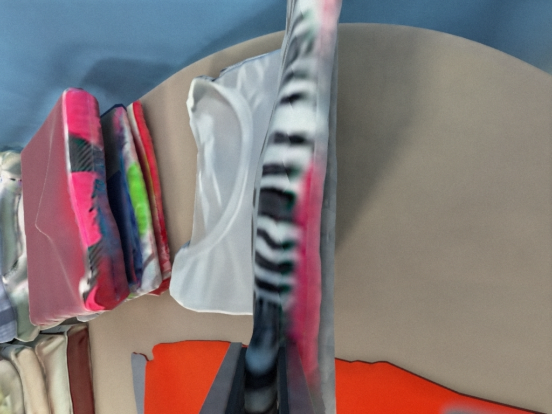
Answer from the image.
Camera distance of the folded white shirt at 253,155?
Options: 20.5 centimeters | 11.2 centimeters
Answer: 20.5 centimeters
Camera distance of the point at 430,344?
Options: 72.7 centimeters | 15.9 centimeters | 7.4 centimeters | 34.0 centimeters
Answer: 15.9 centimeters
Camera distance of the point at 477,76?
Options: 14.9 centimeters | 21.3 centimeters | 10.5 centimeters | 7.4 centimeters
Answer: 14.9 centimeters
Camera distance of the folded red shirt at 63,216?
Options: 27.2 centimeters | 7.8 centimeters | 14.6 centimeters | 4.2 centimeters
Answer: 27.2 centimeters
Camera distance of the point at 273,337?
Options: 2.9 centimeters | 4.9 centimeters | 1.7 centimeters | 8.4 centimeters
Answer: 8.4 centimeters
